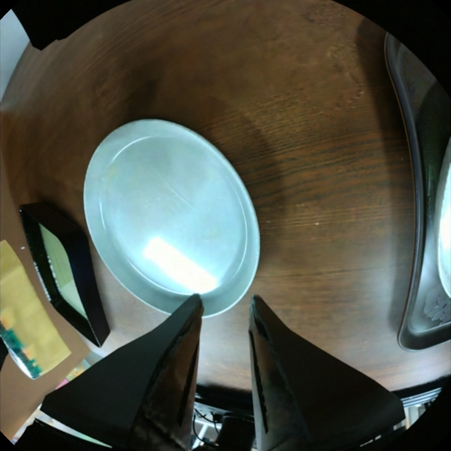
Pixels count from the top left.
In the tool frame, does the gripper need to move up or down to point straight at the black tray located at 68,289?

Down.

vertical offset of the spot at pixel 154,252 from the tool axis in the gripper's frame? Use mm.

31 millimeters down.

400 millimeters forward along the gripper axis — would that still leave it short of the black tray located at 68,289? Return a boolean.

False

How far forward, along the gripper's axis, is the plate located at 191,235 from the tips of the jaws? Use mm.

86 millimeters.

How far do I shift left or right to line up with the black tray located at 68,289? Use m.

0.330 meters to the left.

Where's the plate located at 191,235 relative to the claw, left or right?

Left.

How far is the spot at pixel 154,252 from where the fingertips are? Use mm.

128 millimeters.

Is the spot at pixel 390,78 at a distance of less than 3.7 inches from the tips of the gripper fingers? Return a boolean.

False

